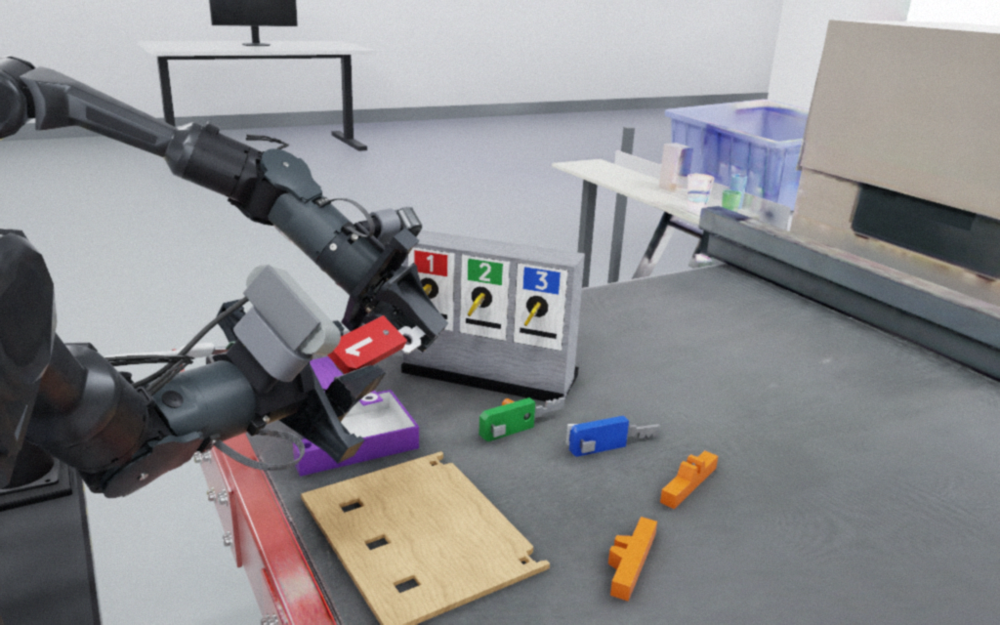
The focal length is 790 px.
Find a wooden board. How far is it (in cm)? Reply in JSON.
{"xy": [470, 562], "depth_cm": 69.2}
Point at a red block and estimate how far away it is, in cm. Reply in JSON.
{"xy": [354, 349], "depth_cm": 69.3}
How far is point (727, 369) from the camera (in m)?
1.07
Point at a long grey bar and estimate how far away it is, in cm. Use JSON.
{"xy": [969, 352], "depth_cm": 109.8}
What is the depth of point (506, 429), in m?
0.89
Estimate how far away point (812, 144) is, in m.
1.45
